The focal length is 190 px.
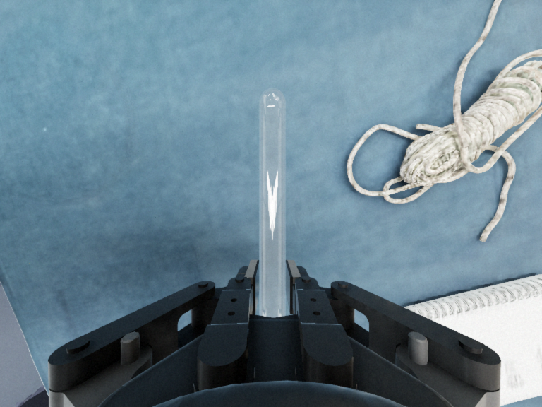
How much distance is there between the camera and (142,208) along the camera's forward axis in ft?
0.720

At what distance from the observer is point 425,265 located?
233mm

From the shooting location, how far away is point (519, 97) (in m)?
0.179

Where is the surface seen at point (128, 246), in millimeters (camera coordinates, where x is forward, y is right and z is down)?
(224, -165, 49)

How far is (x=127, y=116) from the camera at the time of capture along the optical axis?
20.8cm

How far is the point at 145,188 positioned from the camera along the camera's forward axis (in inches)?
8.54

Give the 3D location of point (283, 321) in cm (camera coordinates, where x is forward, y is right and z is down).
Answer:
(7.2, 0.5, 4.4)

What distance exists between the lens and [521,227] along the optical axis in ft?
0.754

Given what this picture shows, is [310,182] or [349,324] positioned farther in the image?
[310,182]

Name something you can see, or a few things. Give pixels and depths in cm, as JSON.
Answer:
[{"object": "glass test tube", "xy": [273, 123], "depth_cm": 13.2}]

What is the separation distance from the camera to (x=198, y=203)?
22.0 cm

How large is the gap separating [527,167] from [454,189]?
3.39 inches

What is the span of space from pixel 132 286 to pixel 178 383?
0.236 metres

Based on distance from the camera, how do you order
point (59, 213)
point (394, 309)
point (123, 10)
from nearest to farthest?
1. point (394, 309)
2. point (123, 10)
3. point (59, 213)

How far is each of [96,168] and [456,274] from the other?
1.434 ft

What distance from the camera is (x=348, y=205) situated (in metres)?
0.223

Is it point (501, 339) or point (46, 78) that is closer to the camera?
point (46, 78)

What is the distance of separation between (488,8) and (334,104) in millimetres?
186
